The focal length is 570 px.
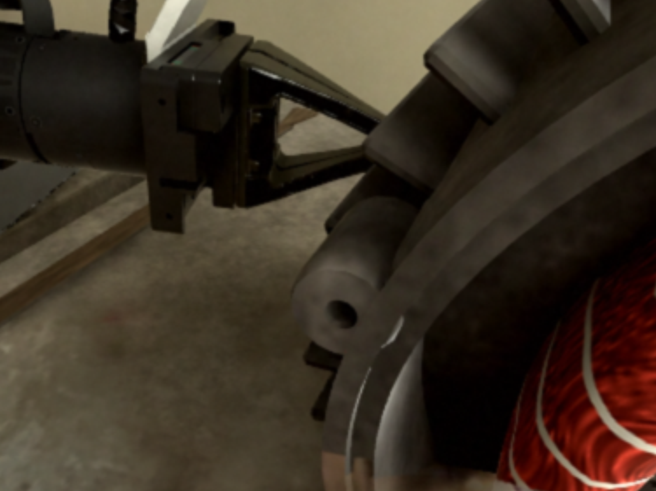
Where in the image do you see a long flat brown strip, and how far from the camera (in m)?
(88, 257), 0.408 m

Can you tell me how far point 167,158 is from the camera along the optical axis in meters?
0.21

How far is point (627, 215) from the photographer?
4.26 inches

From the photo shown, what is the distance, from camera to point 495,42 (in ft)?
0.37

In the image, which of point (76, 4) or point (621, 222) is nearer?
point (621, 222)

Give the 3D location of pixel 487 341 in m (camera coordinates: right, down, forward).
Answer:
(0.038, 0.023, 0.134)

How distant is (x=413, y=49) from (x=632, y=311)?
1.958 ft

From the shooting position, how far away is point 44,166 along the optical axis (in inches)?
19.95

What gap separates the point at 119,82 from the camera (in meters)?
0.23

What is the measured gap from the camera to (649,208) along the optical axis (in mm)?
106

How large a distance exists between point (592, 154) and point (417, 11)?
605 millimetres

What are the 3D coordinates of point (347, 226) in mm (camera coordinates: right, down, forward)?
(4, -3, 102)

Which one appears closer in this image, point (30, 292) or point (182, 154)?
point (182, 154)

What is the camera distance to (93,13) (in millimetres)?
846

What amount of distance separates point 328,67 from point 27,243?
40.3cm

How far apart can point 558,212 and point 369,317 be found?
48 millimetres

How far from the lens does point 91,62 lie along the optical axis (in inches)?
9.05

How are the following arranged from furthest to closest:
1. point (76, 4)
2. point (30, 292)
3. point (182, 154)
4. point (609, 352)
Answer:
point (76, 4) > point (30, 292) > point (182, 154) > point (609, 352)
